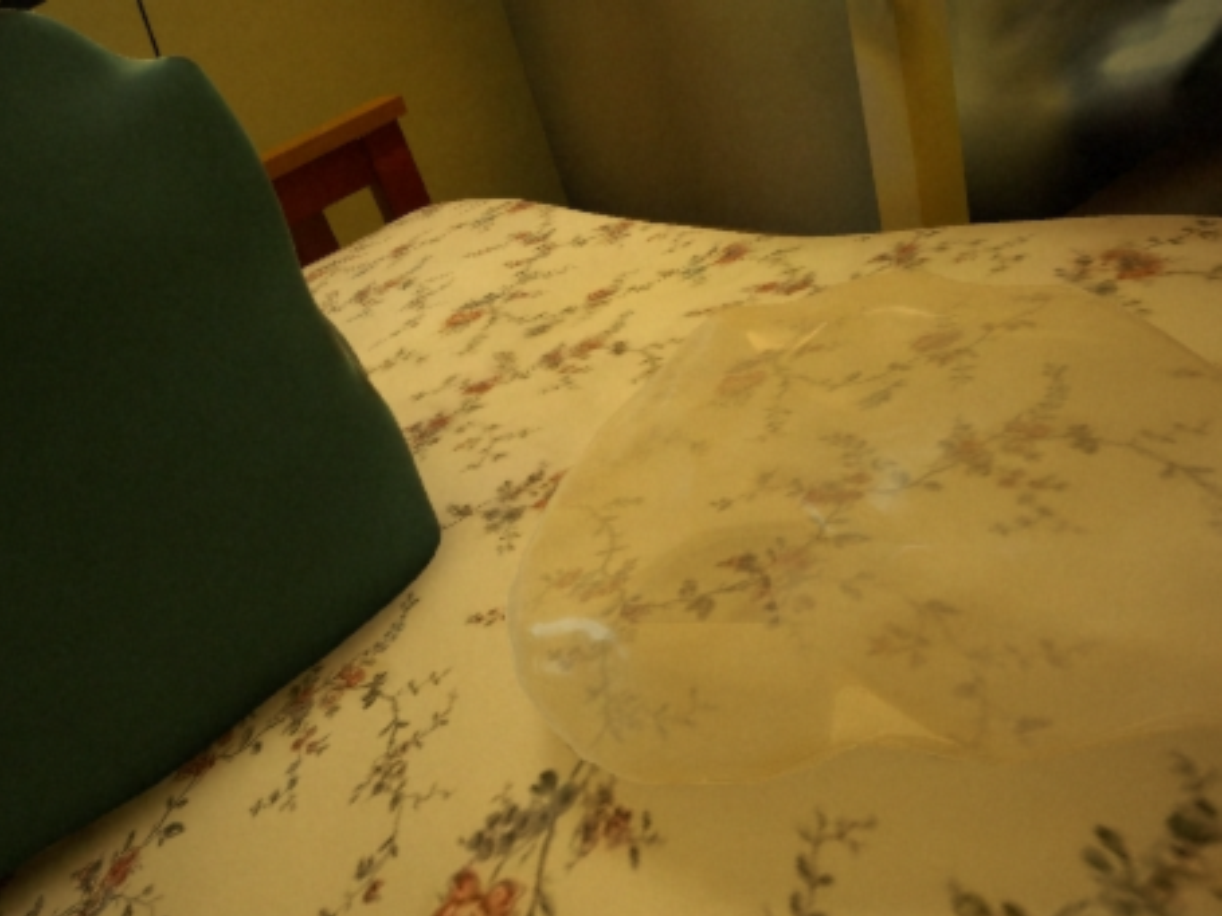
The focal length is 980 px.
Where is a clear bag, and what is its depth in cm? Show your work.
Position in the image: (667, 584)
Endpoints: (863, 277), (863, 746)
Apparent span = 746 - 277 = 469 px
Real span: about 12.6 cm
Distance from the camera = focal length * real span / apparent span = 980 * 12.6 / 469 = 26.3 cm
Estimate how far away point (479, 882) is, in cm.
32.9
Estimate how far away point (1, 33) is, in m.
0.377
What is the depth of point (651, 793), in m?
0.329
